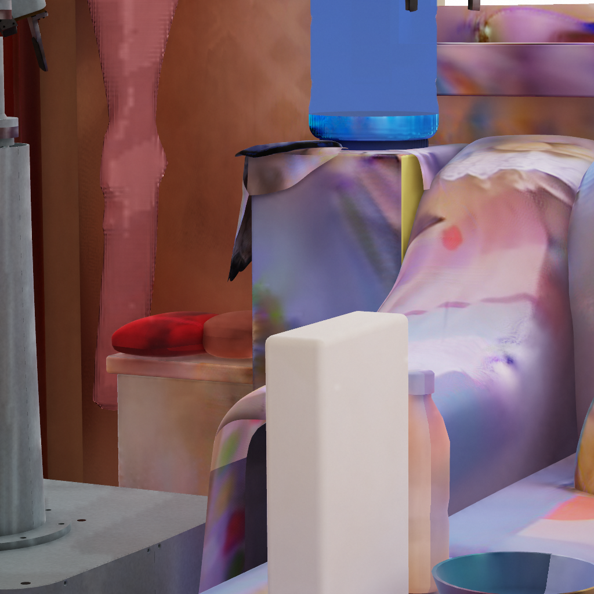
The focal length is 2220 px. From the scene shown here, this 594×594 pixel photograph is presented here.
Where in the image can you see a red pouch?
(147, 338)

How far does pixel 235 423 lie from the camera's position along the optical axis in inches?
113.06

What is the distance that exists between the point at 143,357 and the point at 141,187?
11.20 inches

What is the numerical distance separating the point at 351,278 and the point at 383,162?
186 mm

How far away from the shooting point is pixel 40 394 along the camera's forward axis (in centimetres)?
382.3

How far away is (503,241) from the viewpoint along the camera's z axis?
3223 mm

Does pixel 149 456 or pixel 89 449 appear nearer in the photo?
pixel 149 456

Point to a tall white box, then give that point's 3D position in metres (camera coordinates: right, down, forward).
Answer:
(354, 485), at (0.052, 0.171, 2.017)

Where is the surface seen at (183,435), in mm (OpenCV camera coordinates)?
(-185, 225, 3605)

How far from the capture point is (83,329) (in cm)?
393.4

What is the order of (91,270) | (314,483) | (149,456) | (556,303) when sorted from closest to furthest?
(314,483) < (556,303) < (149,456) < (91,270)

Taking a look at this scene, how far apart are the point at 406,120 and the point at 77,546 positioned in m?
0.934

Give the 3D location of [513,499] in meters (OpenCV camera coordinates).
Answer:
(0.281, 0.263, 2.871)

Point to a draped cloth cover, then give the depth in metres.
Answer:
(268,180), 3.393 metres

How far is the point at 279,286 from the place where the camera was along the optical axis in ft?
11.187

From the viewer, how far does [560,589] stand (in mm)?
2104

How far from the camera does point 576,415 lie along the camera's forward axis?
3.204 metres

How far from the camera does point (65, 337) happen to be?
3.896m

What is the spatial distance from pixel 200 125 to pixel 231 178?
108 mm

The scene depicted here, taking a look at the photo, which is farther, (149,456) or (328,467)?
(149,456)
